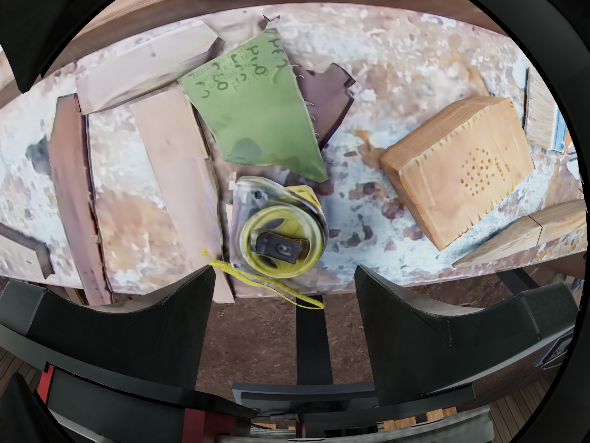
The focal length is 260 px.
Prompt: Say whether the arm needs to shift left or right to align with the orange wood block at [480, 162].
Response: right

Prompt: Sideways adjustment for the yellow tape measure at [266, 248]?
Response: left 0.012 m

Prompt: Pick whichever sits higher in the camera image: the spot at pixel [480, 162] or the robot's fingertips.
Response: the spot at pixel [480, 162]

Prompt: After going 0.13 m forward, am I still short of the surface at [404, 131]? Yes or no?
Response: no

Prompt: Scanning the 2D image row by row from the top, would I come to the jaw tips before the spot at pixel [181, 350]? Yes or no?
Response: yes

